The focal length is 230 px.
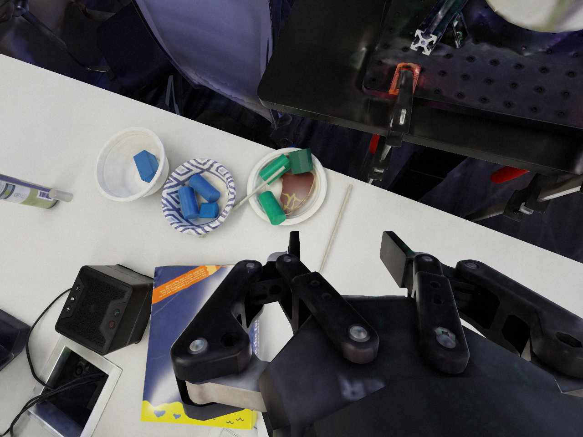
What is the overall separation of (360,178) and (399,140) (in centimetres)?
96.7

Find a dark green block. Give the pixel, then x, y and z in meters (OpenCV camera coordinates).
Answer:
(301, 166), at (0.017, -0.092, 0.416)

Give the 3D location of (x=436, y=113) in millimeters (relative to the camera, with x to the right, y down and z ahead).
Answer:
(179, -130, 289)

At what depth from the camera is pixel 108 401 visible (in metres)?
0.435

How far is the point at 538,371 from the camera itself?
0.066 meters

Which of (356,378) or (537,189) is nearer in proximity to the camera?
(356,378)

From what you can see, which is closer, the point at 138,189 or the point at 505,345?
the point at 505,345

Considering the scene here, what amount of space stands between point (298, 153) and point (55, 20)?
164.6 cm

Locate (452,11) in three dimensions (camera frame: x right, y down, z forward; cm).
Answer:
(18.5, -23.9, 27.0)

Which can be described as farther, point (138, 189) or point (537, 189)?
point (138, 189)

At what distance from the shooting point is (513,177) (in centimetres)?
37.5

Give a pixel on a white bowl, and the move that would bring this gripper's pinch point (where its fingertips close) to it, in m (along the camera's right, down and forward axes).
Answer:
(118, 162), offset (-0.405, -0.135, 0.331)

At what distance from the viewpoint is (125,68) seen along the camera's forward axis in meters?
1.051

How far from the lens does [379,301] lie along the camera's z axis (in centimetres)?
9.4

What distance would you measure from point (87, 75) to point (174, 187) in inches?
59.32

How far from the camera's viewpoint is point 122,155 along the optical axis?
50.3 centimetres

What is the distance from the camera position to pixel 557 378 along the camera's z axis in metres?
0.070

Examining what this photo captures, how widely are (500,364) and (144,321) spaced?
0.526 meters

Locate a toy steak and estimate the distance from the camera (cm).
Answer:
(294, 200), 43.3 cm

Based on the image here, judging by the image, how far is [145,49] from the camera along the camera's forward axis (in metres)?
1.055
